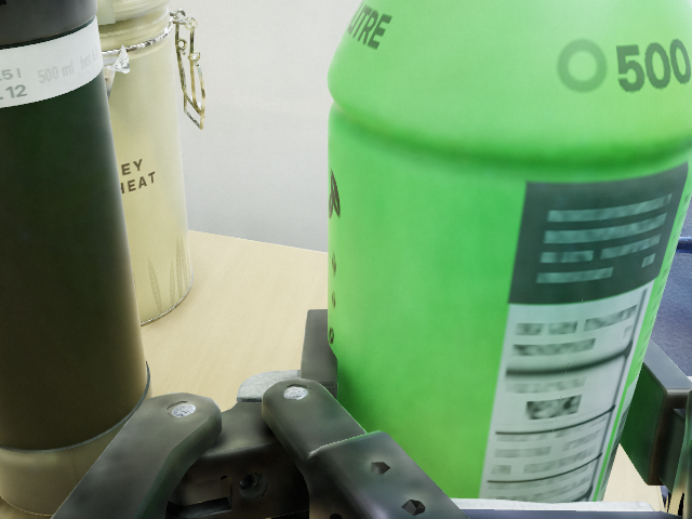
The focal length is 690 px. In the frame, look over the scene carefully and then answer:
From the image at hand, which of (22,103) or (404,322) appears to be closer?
(404,322)

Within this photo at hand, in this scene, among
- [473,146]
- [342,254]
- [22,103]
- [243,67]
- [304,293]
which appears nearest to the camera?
[473,146]

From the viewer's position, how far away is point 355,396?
0.135 metres

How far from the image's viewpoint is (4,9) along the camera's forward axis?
164mm

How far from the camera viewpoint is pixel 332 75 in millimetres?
117

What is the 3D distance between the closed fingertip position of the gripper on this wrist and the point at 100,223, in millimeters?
115

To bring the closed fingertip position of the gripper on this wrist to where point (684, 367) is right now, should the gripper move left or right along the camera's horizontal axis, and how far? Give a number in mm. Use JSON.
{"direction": "right", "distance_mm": 700}

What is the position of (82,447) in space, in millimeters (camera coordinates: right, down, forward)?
(-92, 66, 243)

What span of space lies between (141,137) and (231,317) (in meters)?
0.106

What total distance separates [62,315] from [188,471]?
11.9 centimetres

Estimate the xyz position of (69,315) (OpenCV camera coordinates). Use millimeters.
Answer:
(-86, 17, 215)

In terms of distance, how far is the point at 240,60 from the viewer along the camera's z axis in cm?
47.0

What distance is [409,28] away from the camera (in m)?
0.101

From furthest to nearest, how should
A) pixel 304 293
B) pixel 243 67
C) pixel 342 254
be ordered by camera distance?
pixel 243 67 → pixel 304 293 → pixel 342 254

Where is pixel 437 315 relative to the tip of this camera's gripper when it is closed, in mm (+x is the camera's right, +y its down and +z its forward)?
(-14, -10, -60)

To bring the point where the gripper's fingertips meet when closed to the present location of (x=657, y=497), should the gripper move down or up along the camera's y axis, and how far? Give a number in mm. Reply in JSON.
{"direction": "down", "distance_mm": 77}

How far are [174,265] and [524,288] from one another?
10.73 inches

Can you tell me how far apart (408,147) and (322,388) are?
45mm

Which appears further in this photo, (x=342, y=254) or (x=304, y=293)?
(x=304, y=293)

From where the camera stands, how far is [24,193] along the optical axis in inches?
7.40

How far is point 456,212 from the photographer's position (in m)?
0.103

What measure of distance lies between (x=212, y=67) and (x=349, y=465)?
426mm

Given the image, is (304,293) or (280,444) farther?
(304,293)

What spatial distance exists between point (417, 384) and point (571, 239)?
0.037m

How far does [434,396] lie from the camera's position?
0.121 meters

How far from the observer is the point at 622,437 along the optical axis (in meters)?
0.149

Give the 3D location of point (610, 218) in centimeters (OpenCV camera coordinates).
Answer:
(3.9, -0.6, 10.2)
